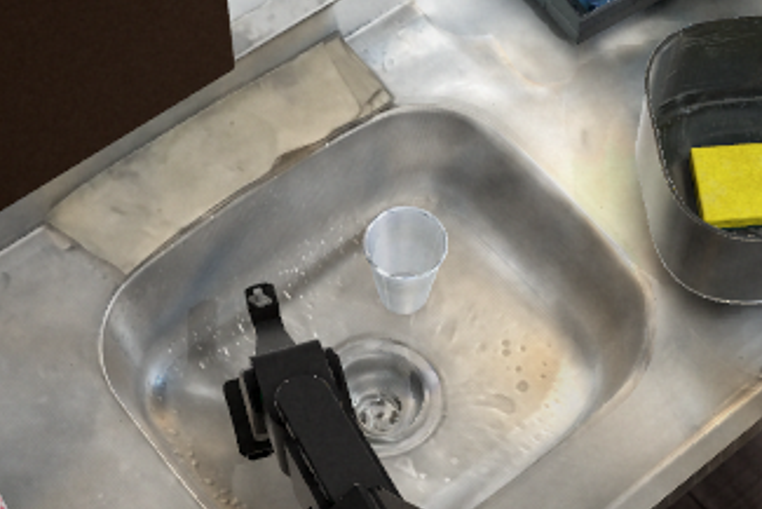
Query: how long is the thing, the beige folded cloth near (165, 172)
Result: It's about 1.0 ft long.
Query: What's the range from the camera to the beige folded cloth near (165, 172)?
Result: Somewhere near 5.1 ft.
